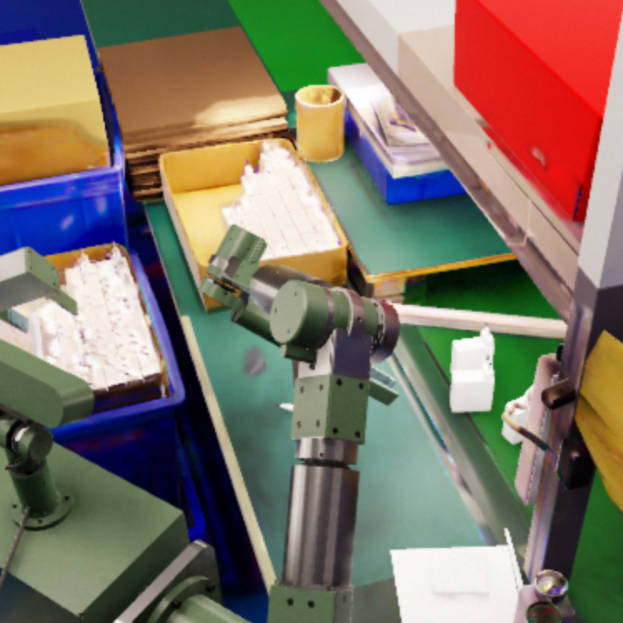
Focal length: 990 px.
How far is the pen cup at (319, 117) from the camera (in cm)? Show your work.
Actual size ≈ 14.4 cm
Edge pixels: (319, 84), (319, 163)
Apparent size = 163 - 84 = 79 px
Distance from the camera = focal length · actual size / apparent size = 990 · 14.4 / 79 = 180.5 cm
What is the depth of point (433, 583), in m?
1.243
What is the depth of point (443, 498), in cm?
135.5
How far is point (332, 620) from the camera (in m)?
0.898
